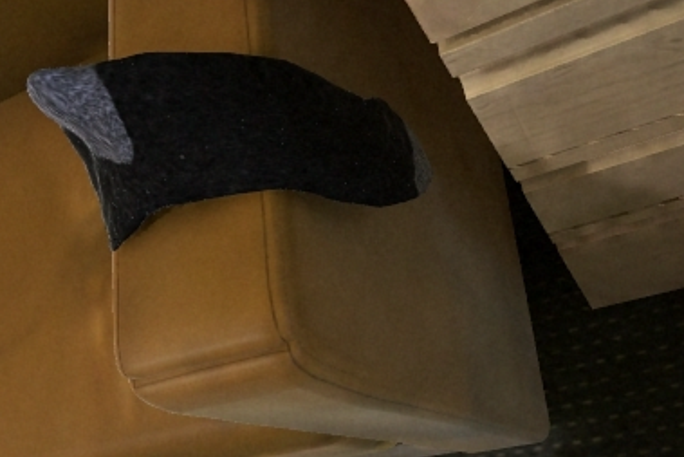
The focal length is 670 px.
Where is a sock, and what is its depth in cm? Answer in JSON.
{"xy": [188, 105], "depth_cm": 29.6}
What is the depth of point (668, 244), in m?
0.639
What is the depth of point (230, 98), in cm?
30.1
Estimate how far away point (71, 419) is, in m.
0.665
